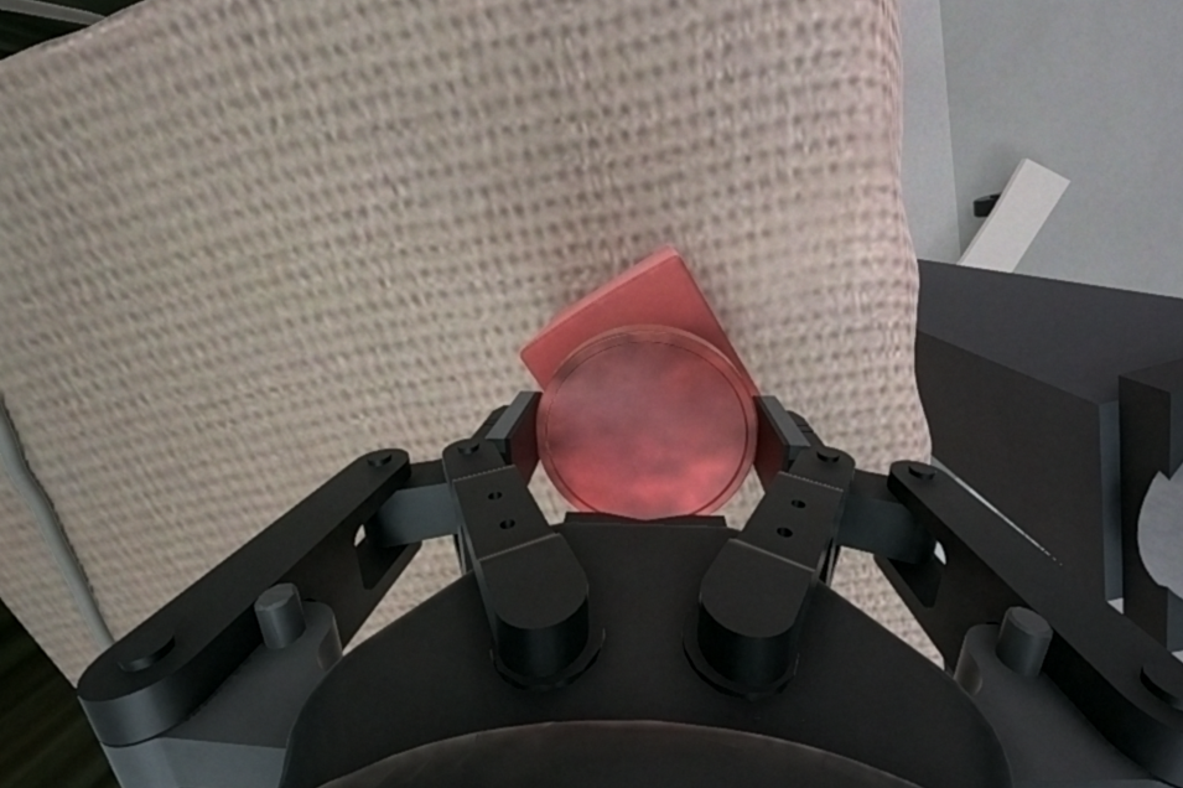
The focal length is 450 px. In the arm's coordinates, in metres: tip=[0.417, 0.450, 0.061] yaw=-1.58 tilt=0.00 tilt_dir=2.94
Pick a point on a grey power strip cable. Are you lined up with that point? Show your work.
Grey power strip cable: pixel (97, 621)
Spot straight below the gripper: (646, 396)
Offset right in the image ~ -0.373 m
Offset up in the image ~ -0.200 m
Image right, in the arm's axes = (cos(yaw), sin(yaw)) = (cos(-1.58), sin(-1.58)) = (-0.009, -1.000)
Image up, in the arm's axes = (-sin(yaw), cos(yaw)) = (1.000, -0.009)
Move = offset right * image right + offset up * image up = -0.373 * (-0.009, -1.000) + (-0.200) * (1.000, -0.009) = (-0.197, 0.375) m
New position = tip + move = (0.417, 0.450) + (-0.197, 0.375) = (0.220, 0.825) m
Length of the move = sqrt((-0.197)**2 + 0.375**2) = 0.424 m
Lined up (within 0.02 m)? 0.424 >= 0.02, so no
